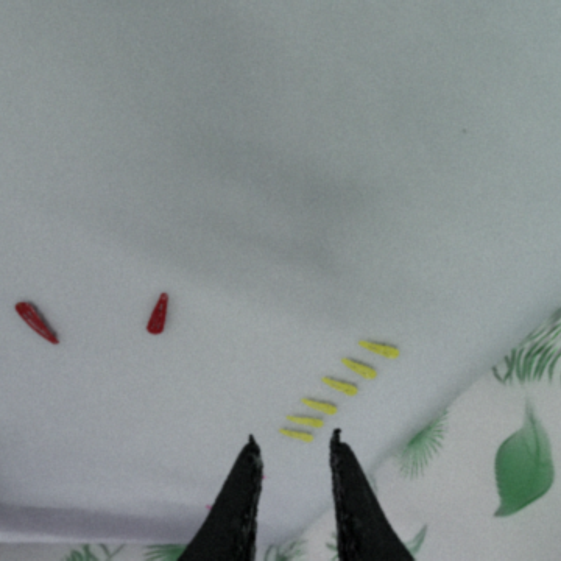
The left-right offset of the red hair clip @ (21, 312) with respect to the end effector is 20.8 centimetres to the left.
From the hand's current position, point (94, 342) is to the left.
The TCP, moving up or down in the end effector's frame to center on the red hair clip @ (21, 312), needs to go 4.0 centimetres down.
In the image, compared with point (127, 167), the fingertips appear lower.
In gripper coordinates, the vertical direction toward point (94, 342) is down.
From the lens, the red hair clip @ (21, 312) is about 25.2 centimetres away.
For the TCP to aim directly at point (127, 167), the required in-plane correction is 10.6 centimetres to the left and 6.4 centimetres up.
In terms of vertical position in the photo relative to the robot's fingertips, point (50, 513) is further down.
